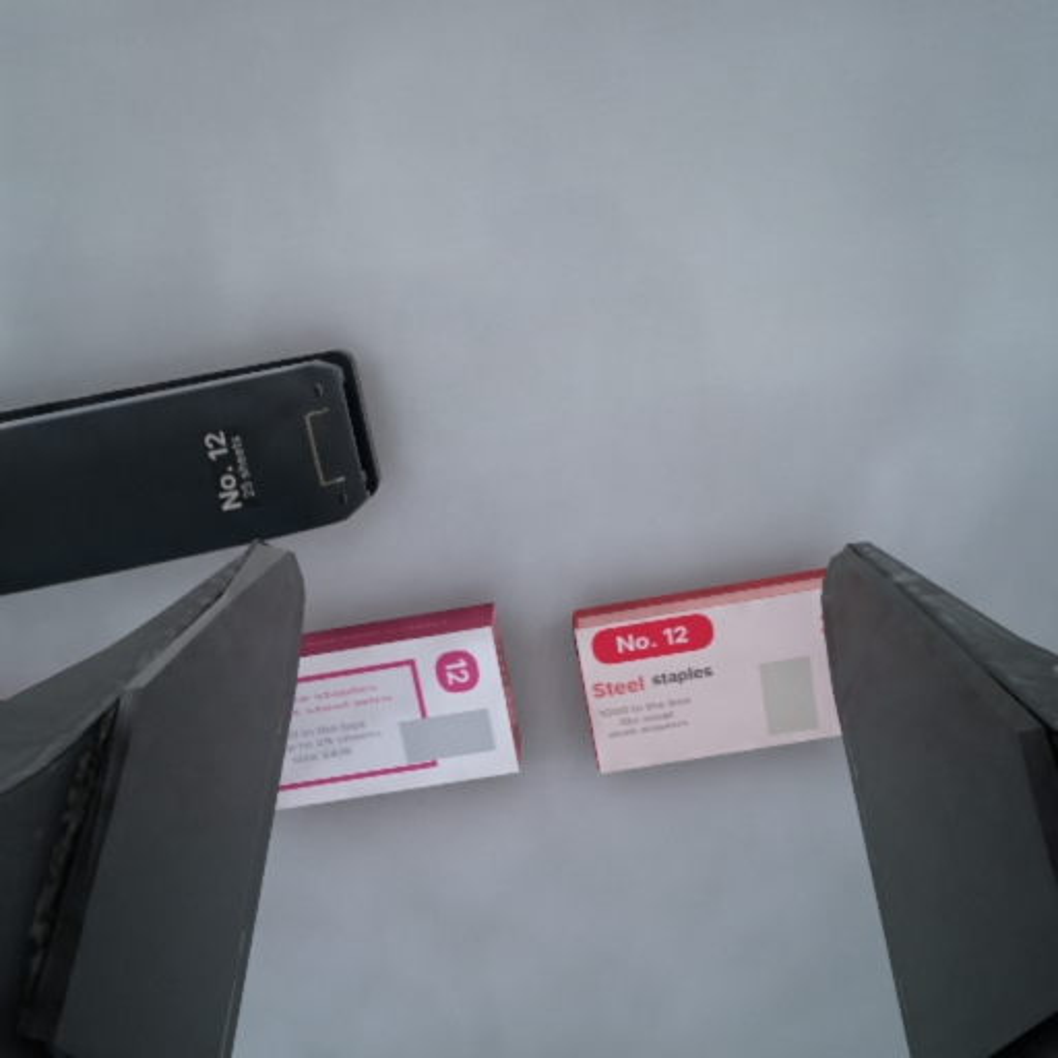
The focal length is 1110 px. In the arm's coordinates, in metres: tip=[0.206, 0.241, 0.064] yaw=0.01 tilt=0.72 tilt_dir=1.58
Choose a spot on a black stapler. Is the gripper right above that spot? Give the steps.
Black stapler: at (263, 463)
Going straight down, the gripper lands at: (551, 411)
Gap right in the image ≈ -0.056 m
Gap up in the image ≈ -0.004 m
Image right, in the arm's axes = (cos(yaw), sin(yaw)) = (cos(0.01), sin(0.01)) = (1.000, 0.010)
Image up, in the arm's axes = (-sin(yaw), cos(yaw)) = (-0.010, 1.000)
Move = gap right × image right + gap up × image up = -0.056 × (1.000, 0.010) + (-0.004) × (-0.010, 1.000) = (-0.056, -0.005) m
Goal = tip + move = (0.206, 0.241) + (-0.056, -0.005) = (0.150, 0.236) m
Distance to move = √((-0.056)² + (-0.005)²) = 0.056 m
Lined up (within 0.02 m)? 0.056 ≥ 0.02, so no
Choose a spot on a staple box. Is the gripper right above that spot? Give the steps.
Staple box: at (736, 682)
Going straight down, the gripper lands at: (551, 411)
Gap right in the image ≈ 0.041 m
Gap up in the image ≈ -0.060 m
Image right, in the arm's axes = (cos(yaw), sin(yaw)) = (cos(0.01), sin(0.01)) = (1.000, 0.010)
Image up, in the arm's axes = (-sin(yaw), cos(yaw)) = (-0.010, 1.000)
Move = gap right × image right + gap up × image up = 0.041 × (1.000, 0.010) + (-0.060) × (-0.010, 1.000) = (0.042, -0.060) m
Goal = tip + move = (0.206, 0.241) + (0.042, -0.060) = (0.248, 0.181) m
Distance to move = √(0.042² + (-0.060)²) = 0.073 m
Lined up (within 0.02 m)? 0.073 ≥ 0.02, so no
